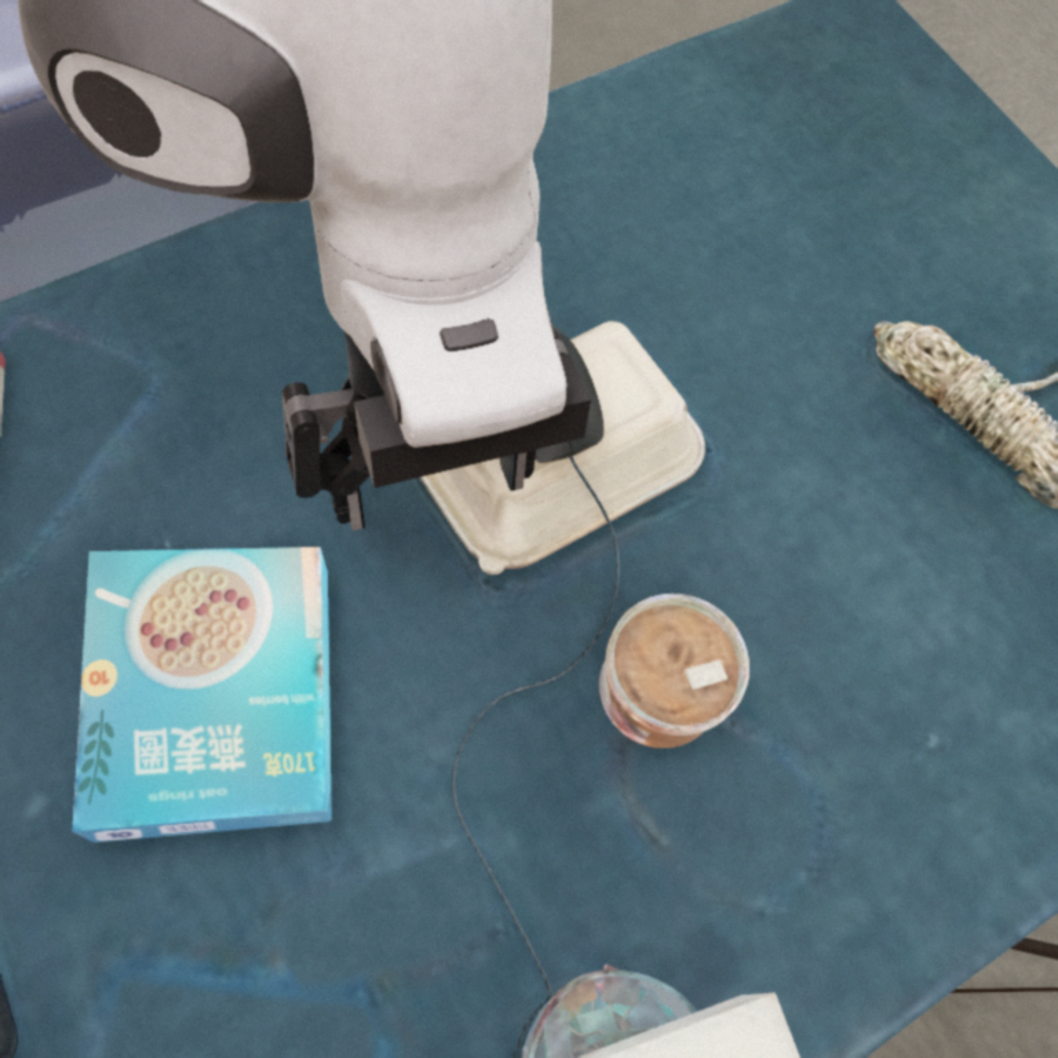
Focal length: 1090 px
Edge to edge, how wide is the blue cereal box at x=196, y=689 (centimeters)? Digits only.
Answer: 14.1
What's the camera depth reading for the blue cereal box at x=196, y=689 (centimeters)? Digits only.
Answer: 63.6
